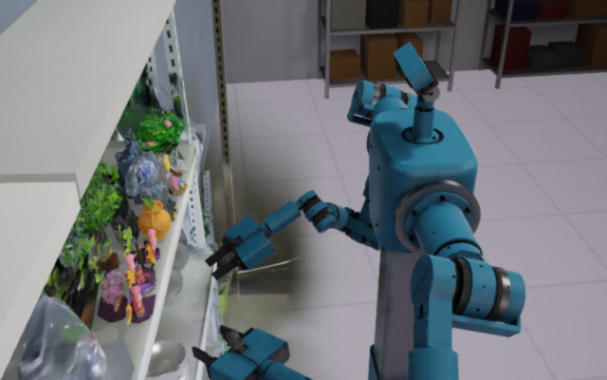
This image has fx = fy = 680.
What margin of depth does the spot at pixel (150, 242) have over the purple aquarium ornament near (112, 303), in m? Number only.

0.21

Tell me the distance from the viewpoint to the colourful seahorse coral ornament near (136, 310). Report lengths in m. Number only.

1.28

What's the depth of the green plant near (159, 124) in this frame, in m? Number only.

1.73

Which is farther away in this picture, the spot at pixel (524, 290) or the orange ornament near (153, 216)?

orange ornament near (153, 216)

how far away is the spot at pixel (485, 328) from the camera in this shot
Report lengths in m. Number only.

1.16

Need depth of the spot at pixel (414, 140) from the camera. Report lengths in m. Number only.

1.44

Estimate, in the real 3D scene, the distance from the colourful seahorse coral ornament near (136, 310) to the green plant near (159, 124). Report lengths in m. Number only.

0.60

